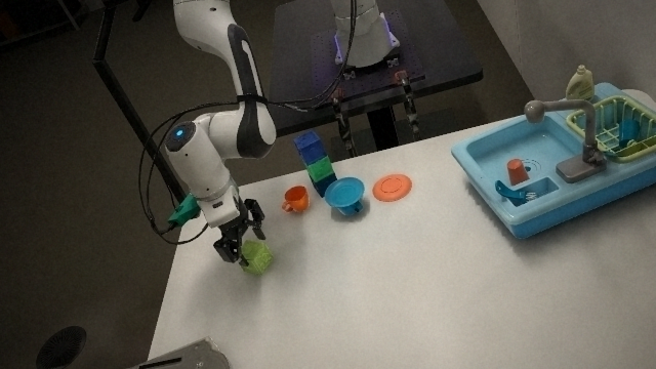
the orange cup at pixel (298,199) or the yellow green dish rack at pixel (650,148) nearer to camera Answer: The yellow green dish rack.
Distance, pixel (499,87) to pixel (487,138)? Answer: 5.0 feet.
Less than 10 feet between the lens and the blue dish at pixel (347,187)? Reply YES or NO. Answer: YES.
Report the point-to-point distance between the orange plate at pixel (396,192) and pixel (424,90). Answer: 1.0 feet.
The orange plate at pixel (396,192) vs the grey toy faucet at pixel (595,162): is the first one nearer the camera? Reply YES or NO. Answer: NO.
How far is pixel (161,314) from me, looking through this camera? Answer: 4.0 feet.
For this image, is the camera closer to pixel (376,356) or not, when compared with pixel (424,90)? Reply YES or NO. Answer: YES.
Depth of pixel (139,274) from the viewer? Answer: 7.8 feet.
